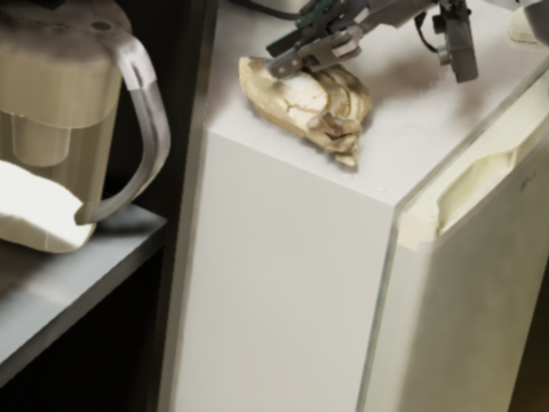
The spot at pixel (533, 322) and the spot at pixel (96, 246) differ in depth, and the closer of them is the spot at pixel (96, 246).
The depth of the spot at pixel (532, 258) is 1.83 meters.
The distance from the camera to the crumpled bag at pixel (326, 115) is 1.44 meters.
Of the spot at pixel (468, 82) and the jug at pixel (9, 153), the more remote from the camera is the spot at pixel (468, 82).
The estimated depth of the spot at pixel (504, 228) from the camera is 1.64 meters.
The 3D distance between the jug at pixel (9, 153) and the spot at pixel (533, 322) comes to 1.51 meters.
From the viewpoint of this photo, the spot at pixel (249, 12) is 1.74 meters away.
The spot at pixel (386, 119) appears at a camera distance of 1.57 meters.
